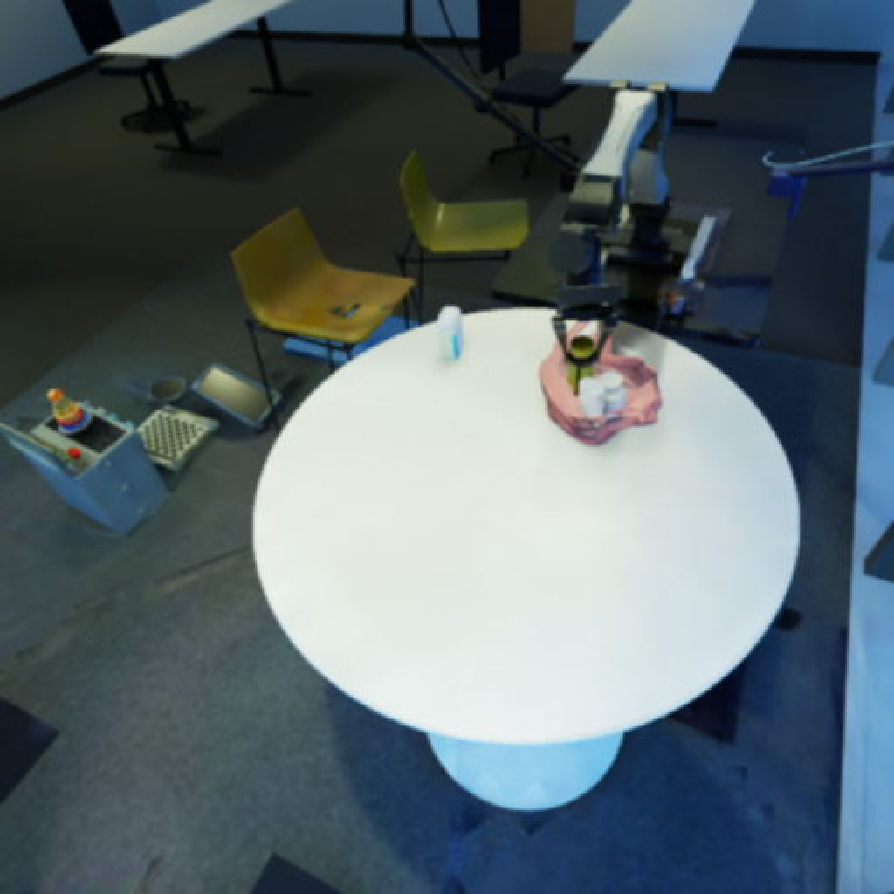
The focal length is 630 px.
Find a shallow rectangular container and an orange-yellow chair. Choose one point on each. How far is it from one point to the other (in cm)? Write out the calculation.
Shallow rectangular container: pixel (261, 411), depth ≈ 278.6 cm
Orange-yellow chair: pixel (275, 280), depth ≈ 206.1 cm
Gap in the image plane ≈ 46.9 cm
Depth gap = 278.6 − 206.1 = 72.5 cm
Total distance = √(gap in the image plane² + depth gap²) = √(46.9² + 72.5²) = 86.3 cm
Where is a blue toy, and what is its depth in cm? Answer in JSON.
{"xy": [117, 500], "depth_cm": 233.4}
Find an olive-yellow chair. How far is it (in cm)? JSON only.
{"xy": [510, 220], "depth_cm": 235.9}
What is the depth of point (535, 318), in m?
1.354
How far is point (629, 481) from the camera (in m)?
1.040
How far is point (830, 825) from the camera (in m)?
1.585
